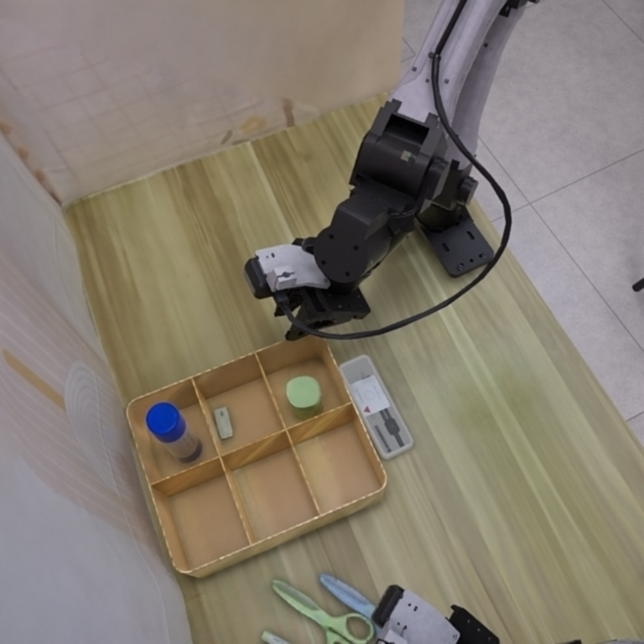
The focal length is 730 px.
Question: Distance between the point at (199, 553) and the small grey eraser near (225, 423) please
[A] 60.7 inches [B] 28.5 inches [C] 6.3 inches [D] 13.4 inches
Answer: C

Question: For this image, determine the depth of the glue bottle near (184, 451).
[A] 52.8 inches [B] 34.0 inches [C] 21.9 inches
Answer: B

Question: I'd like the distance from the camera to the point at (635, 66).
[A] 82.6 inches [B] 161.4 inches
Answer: A

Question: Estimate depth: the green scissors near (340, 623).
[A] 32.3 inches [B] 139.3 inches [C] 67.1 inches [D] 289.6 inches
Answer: A

